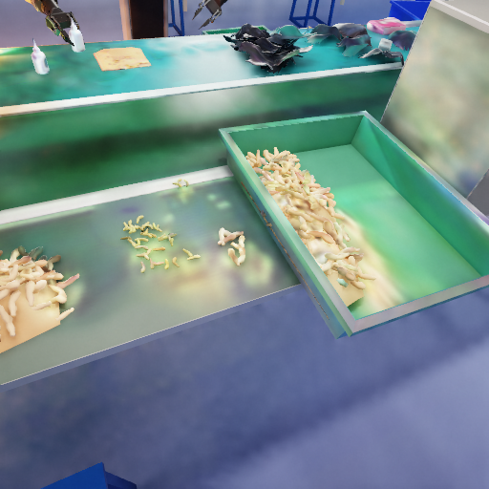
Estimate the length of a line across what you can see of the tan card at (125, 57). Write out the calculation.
Physical span: about 16.6 cm
Opposite edges: (96, 60), (145, 56)
Span in the image = sqrt((145 - 96)^2 + (60 - 56)^2) = 49 px
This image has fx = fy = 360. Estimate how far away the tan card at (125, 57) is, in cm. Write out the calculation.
Depth = focal length * physical span / span in the image = 360 * 16.6 / 49 = 122.0 cm
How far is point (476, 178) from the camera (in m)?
0.767
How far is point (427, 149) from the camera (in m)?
0.854
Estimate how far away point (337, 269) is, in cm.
66.2
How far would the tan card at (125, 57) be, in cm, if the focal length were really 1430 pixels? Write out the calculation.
Depth = focal length * physical span / span in the image = 1430 * 16.6 / 49 = 484.4 cm
